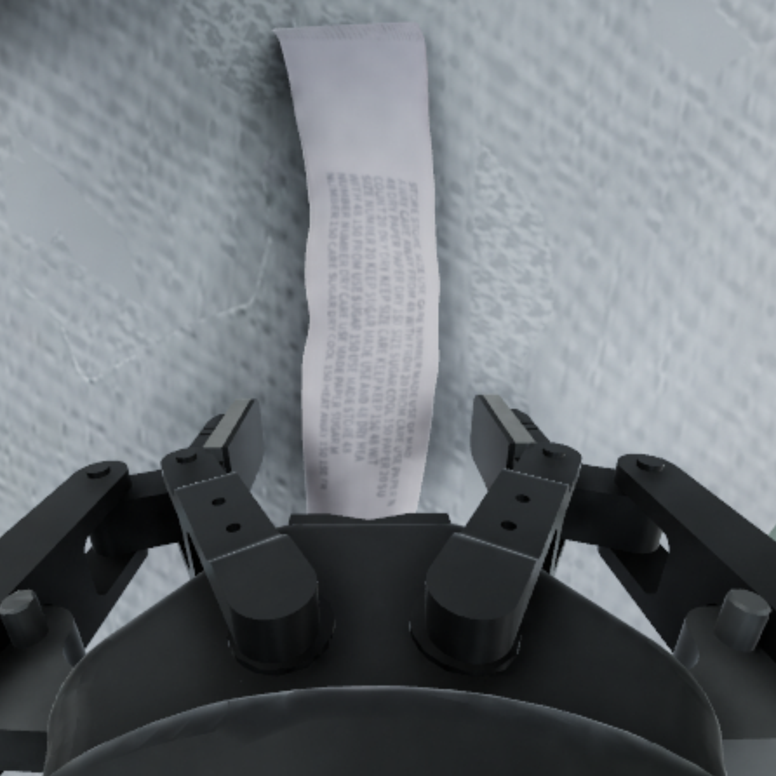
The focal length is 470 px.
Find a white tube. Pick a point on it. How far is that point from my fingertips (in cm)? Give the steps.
Where the fingertips would meet: pixel (365, 422), depth ~ 15.6 cm
White tube: pixel (359, 371), depth ~ 14.2 cm
Forward = object depth - fingertip depth = 14.2 - 15.6 = -1.4 cm
Right of the fingertips ~ -0.3 cm
Down from the fingertips ~ -1.6 cm
Straight-line distance = sqrt(forward**2 + right**2 + down**2) = sqrt((-1.4)**2 + (-0.3)**2 + (-1.6)**2) = 2.1 cm
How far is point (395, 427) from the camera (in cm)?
14.6
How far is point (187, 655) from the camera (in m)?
0.063
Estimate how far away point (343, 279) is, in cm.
13.7
